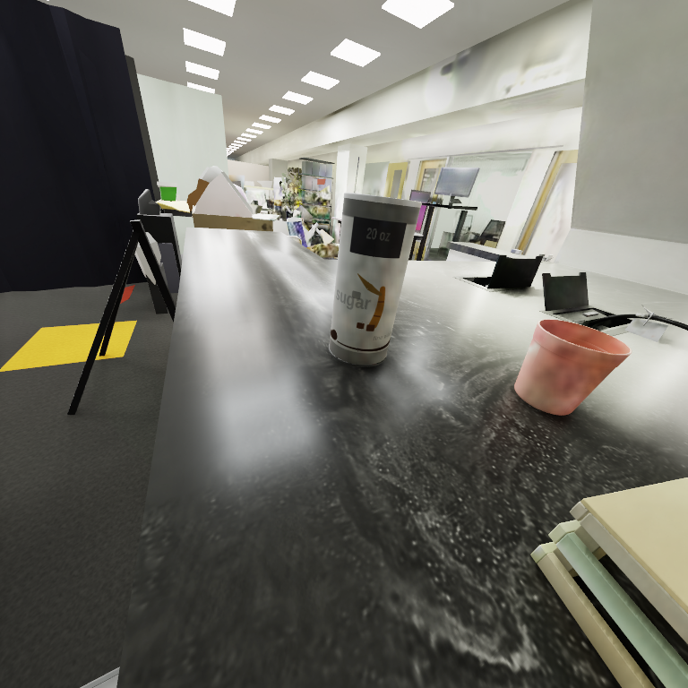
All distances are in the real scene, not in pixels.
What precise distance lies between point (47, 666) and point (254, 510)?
3.812 feet

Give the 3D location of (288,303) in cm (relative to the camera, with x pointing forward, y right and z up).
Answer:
(46.4, -10.0, 7.3)

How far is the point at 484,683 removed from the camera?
0.113 metres

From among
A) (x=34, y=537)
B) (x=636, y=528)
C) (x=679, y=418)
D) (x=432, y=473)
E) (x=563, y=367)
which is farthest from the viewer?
(x=34, y=537)

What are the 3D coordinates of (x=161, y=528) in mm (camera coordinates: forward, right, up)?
(149, -104, -106)

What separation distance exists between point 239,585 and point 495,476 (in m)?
0.188

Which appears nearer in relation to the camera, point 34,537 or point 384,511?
point 384,511

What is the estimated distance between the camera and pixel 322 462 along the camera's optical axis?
197mm

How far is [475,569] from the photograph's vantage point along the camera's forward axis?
14.9 centimetres

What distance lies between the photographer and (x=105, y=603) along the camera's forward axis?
794 millimetres

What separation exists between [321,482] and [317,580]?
0.054 m

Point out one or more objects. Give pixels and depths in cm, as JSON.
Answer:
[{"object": "white canister", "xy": [376, 245], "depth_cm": 24.5}, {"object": "socket lid", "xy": [510, 276], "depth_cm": 72.9}, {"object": "black cable", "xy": [636, 325], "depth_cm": 53.4}, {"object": "salmon pink cup", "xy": [564, 369], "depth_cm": 24.9}, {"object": "slatted stand", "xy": [637, 548], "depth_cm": 11.2}]

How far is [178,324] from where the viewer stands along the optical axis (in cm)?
35.3

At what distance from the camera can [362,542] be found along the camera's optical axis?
155 millimetres

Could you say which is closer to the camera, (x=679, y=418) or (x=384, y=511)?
(x=384, y=511)

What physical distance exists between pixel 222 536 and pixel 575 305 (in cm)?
84.4

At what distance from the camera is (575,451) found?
0.236m

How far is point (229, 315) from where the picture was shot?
0.395m
